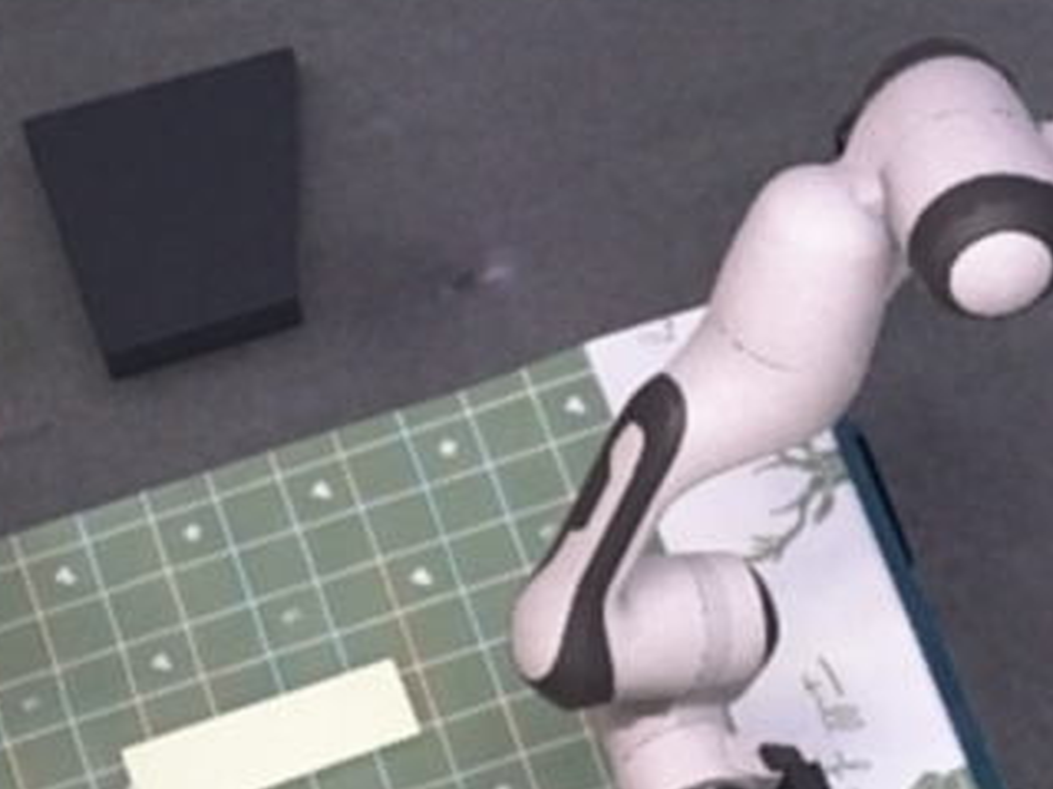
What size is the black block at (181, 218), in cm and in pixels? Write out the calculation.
True span ≈ 21.9 cm
Opposite edges: (66, 251), (303, 185)
Apparent span = √((303 − 66)² + (251 − 185)²) = 246 px
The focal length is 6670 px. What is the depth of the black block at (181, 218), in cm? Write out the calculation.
Depth = focal length × true span / apparent span = 6670 × 21.9 / 246 = 593.8 cm
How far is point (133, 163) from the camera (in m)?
5.979
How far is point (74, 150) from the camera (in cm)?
599.4
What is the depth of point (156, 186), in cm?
596.4
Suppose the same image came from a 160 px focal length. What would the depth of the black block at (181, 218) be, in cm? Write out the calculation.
Depth = focal length × true span / apparent span = 160 × 21.9 / 246 = 14.2 cm
